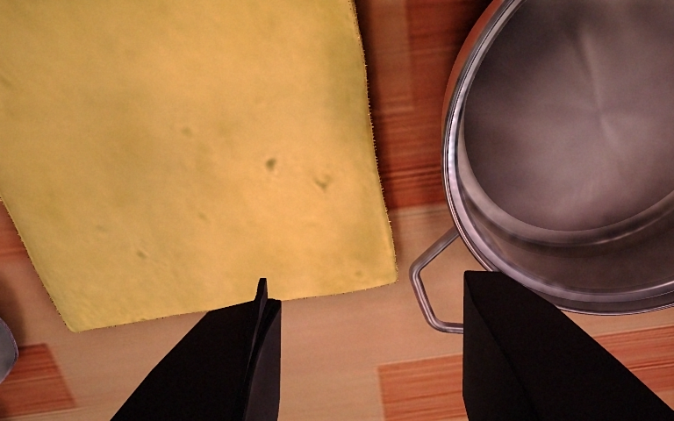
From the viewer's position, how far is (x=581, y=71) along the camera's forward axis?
5.24 inches

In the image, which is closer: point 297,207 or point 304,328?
point 297,207

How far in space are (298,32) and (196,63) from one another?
0.087ft

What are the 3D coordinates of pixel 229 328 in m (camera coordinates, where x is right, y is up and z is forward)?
(-0.014, -0.016, 0.065)

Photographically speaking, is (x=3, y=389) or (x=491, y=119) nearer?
(x=491, y=119)

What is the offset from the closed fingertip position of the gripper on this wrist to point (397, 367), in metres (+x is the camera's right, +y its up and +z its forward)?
(0.017, -0.034, 0.097)

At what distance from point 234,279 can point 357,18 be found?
82mm

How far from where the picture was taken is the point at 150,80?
0.402 feet

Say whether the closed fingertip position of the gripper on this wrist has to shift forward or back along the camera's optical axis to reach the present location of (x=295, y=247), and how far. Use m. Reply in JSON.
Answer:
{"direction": "forward", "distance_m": 0.065}

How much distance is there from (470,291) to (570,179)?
0.302 feet

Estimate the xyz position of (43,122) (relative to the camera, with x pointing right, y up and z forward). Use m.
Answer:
(-0.075, 0.023, 0.126)

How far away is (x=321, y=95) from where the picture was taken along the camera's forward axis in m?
0.13

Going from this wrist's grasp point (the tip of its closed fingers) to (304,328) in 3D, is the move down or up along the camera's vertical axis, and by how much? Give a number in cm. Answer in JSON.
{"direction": "down", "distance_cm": 1.9}

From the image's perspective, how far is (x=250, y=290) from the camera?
0.15 metres

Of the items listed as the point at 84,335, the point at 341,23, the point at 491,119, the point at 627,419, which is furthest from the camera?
the point at 84,335

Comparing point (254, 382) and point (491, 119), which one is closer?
point (254, 382)

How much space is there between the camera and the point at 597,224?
15.3 centimetres

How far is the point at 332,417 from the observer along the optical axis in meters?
0.18

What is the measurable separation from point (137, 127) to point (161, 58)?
0.064 feet

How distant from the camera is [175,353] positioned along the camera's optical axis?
0.197 feet

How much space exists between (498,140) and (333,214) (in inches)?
2.02

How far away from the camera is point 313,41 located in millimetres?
120

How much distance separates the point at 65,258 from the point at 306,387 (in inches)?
3.60

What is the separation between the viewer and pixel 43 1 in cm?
11.2

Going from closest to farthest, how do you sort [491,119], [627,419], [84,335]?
[627,419] → [491,119] → [84,335]

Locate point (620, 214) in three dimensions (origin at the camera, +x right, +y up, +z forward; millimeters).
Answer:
(88, -1, 152)

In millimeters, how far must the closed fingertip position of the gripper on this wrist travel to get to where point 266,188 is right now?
68
